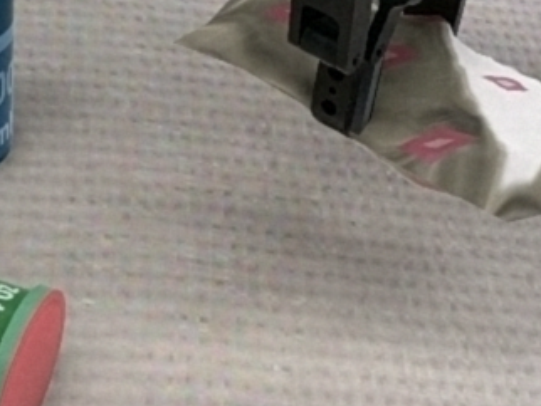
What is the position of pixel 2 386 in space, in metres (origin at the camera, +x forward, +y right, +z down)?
(0.559, -0.095, 0.065)

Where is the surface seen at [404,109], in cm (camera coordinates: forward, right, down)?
(57.1, 4.9, -3.4)

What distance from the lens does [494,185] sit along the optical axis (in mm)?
561

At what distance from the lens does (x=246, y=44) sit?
1.954 ft

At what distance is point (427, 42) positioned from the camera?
0.589m

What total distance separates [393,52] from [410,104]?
26 millimetres

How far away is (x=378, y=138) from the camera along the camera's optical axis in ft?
1.861

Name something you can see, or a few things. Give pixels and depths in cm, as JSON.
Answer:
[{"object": "crumpled wrapper", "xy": [456, 106], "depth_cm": 57.4}]

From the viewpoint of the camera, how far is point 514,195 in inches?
22.20

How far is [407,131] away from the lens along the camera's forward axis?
567mm

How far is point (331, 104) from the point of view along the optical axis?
0.564m

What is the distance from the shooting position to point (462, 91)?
1.897 ft
